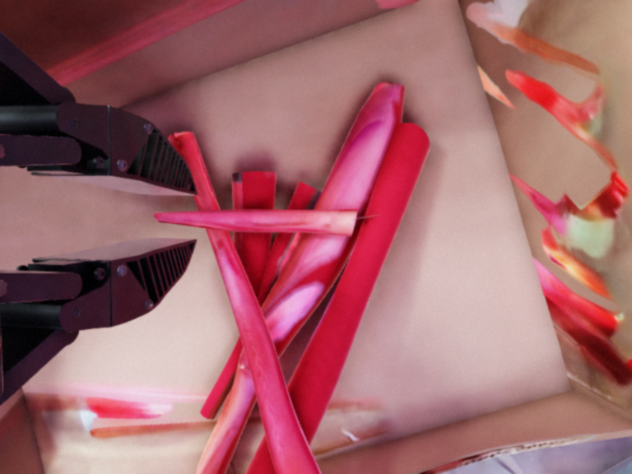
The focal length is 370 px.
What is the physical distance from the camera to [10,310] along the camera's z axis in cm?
10.1

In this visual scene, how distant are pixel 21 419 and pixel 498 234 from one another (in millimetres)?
295

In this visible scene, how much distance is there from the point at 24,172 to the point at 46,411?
14.2 centimetres

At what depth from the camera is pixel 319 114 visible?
7.97 inches

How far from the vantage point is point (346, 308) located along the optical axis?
0.171m

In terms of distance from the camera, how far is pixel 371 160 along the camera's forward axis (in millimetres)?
182

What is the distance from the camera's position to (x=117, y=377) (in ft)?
0.709

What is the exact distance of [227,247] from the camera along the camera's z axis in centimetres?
18.0

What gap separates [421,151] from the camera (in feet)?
0.602

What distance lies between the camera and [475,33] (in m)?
0.191

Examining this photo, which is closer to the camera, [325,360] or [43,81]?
[43,81]

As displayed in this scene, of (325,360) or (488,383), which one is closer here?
(325,360)

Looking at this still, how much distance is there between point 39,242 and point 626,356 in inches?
12.39

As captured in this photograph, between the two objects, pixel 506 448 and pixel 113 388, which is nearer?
pixel 506 448

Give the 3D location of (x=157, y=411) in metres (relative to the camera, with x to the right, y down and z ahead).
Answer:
(-0.094, 0.103, 0.216)

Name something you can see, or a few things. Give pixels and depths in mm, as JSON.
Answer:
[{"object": "thin red stick", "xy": [299, 221], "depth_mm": 176}]

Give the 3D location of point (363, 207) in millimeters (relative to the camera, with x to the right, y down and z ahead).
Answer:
(24, -15, 186)

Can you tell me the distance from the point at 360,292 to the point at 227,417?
4.12 inches
